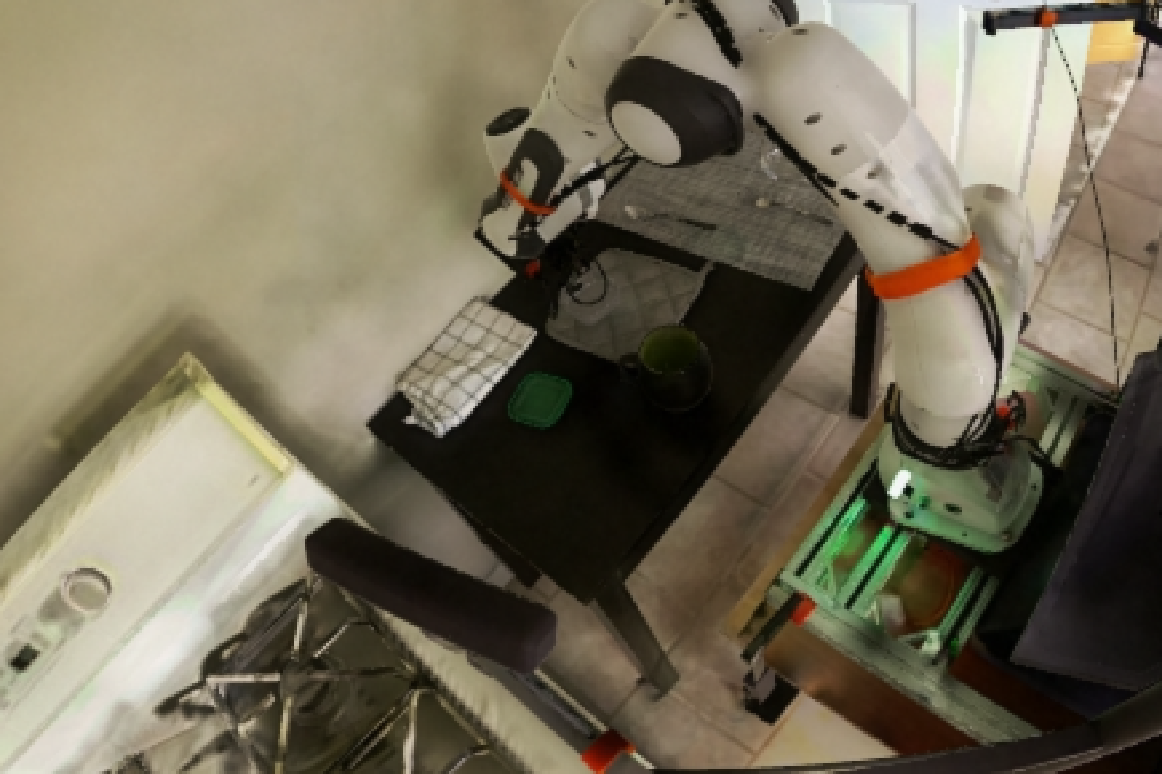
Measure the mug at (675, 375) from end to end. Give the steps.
Actual size ≈ 11.8 cm
Opposite edges: (642, 342), (700, 400)
Size in pixels = √((700 - 642)² + (400 - 342)²) = 82 px
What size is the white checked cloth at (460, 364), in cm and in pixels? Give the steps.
Actual size ≈ 25.0 cm
Opposite edges: (409, 424), (507, 312)
Size in pixels = √((507 - 409)² + (424 - 312)²) = 149 px
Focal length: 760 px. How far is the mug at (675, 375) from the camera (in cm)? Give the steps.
Distance = focal length · actual size / size in pixels = 760 · 11.8 / 82 = 109.4 cm
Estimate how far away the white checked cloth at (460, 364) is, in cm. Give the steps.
Distance = focal length · actual size / size in pixels = 760 · 25.0 / 149 = 127.5 cm
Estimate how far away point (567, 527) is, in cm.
102.6
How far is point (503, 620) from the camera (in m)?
0.384
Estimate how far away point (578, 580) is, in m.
0.970
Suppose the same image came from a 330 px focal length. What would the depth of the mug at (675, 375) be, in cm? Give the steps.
Distance = focal length · actual size / size in pixels = 330 · 11.8 / 82 = 47.5 cm
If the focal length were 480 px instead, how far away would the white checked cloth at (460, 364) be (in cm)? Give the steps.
Distance = focal length · actual size / size in pixels = 480 · 25.0 / 149 = 80.5 cm
